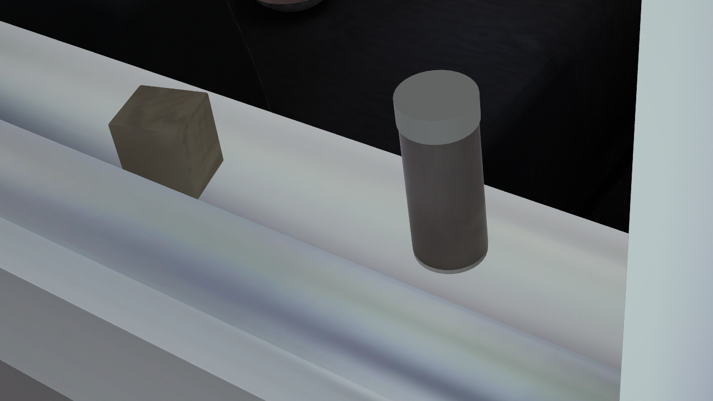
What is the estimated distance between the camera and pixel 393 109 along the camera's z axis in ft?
5.216

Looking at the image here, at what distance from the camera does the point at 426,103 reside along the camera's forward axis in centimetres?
62.6

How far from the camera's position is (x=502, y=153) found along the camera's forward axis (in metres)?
1.582

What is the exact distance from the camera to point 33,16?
1.376 meters

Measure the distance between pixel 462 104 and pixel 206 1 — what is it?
2.661ft

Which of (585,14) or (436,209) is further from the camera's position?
(585,14)

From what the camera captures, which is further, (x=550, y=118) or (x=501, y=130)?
(x=550, y=118)

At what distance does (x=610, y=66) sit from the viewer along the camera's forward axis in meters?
1.820

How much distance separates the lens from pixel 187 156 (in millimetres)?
737

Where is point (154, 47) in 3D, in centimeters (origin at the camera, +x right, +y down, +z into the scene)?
(-23.3, -17.6, 132.4)

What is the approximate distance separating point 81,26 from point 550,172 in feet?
2.488

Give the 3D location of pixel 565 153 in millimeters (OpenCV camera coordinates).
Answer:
(321, -72, 1775)

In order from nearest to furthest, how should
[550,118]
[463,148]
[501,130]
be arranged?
[463,148] → [501,130] → [550,118]

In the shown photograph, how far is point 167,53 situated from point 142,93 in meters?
0.604

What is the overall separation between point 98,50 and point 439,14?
0.611 metres

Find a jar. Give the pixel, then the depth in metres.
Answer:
[448,233], 0.665 metres

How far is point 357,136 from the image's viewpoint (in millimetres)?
1553

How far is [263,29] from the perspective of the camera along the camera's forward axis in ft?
5.861
